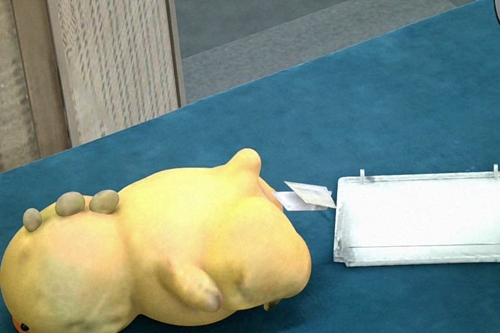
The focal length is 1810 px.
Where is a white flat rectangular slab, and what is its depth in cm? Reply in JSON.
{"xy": [461, 221], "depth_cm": 135.0}
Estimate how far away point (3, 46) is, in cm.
157.0
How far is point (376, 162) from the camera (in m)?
1.422
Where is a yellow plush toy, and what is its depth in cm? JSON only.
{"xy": [216, 261], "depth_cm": 122.2}
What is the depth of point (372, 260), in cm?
132.1
